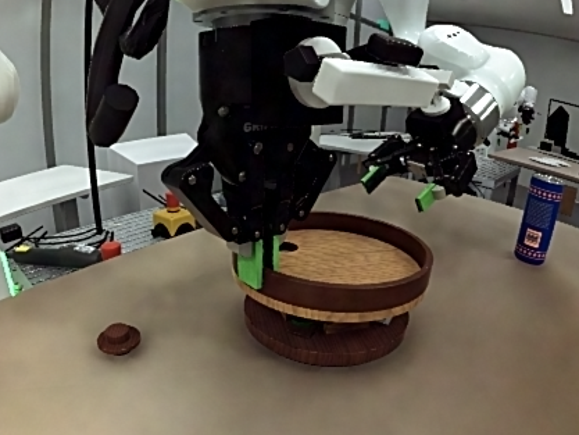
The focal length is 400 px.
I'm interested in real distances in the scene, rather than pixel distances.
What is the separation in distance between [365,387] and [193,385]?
132 mm

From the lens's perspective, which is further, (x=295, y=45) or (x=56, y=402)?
(x=56, y=402)

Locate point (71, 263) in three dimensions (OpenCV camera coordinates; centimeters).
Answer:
(-43.2, 7.7, 71.2)

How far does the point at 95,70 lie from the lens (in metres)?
0.238

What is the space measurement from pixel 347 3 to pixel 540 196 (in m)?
0.645

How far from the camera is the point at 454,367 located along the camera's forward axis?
1.001 ft

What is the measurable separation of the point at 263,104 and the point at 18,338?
1.025 feet

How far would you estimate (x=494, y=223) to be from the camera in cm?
72.6

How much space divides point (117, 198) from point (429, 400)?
5.971 ft

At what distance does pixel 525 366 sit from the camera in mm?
304

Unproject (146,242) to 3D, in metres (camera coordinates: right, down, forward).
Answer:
(-0.328, 0.051, 0.881)

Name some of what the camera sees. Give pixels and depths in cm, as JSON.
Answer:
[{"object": "plug", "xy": [125, 334], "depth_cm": 30.2}]

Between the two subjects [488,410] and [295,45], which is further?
[488,410]

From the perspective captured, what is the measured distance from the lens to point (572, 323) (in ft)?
1.233

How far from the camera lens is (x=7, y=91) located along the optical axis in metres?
0.447

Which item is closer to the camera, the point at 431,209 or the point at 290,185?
the point at 290,185

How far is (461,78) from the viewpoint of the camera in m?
0.538

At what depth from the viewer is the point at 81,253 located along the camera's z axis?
71.1cm
